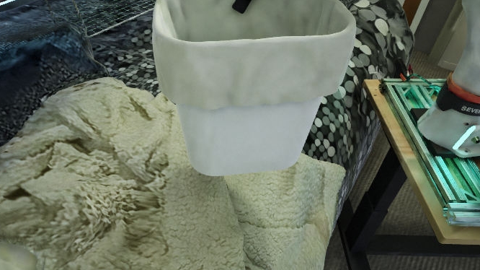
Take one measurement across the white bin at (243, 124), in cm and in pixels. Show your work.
Physical span ≈ 25.1 cm
Opposite edges: (157, 82), (345, 74)
Span in the image = √((345 − 157)² + (82 − 74)²) = 188 px
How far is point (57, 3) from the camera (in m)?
1.555
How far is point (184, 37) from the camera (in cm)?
53.2
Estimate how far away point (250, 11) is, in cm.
52.9
